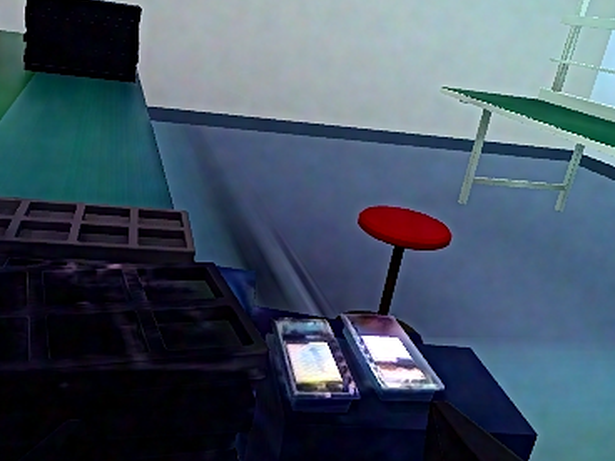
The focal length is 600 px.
**Question:** For the log: distance between the shallow bin located at column 326, row 334 and the white rectangular block located at column 386, row 359?
**Answer:** 9.1 centimeters

**Question:** Work out how far the spot at pixel column 303, row 329 is from the spot at pixel column 208, row 269.
**Answer:** 37.2 centimeters

**Question:** Distance from camera: which is greater, the spot at pixel column 109, row 278 or the shallow bin located at column 326, row 334?
**Answer:** the shallow bin located at column 326, row 334

**Question:** How far is the spot at pixel column 76, row 299 from me, looking through this camera?
**Answer:** 48.9 centimeters

**Question:** What is the Euclidean distance between the spot at pixel column 76, row 299 and the spot at pixel column 109, row 278?
**Answer:** 4.1 centimeters

